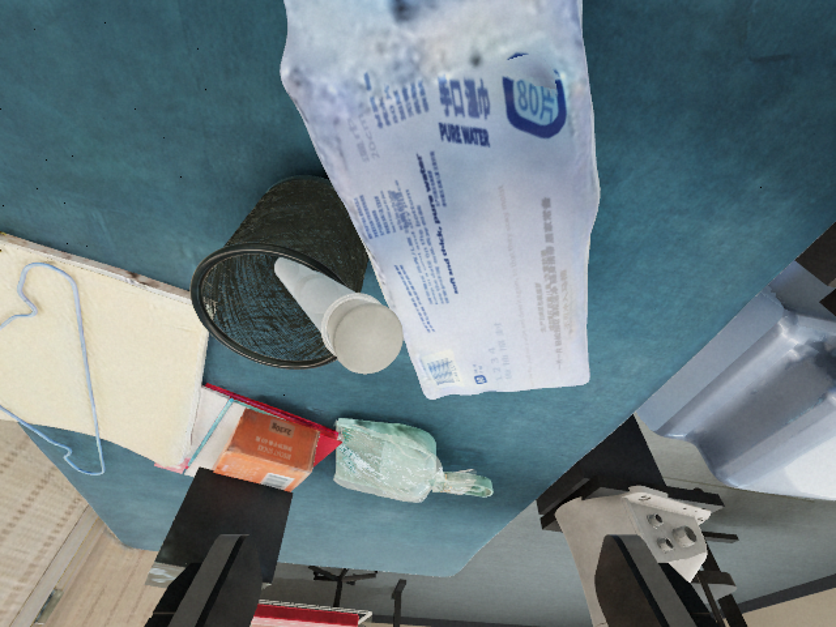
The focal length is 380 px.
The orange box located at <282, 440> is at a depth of forty-one centimetres.
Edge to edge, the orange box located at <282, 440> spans nine centimetres.
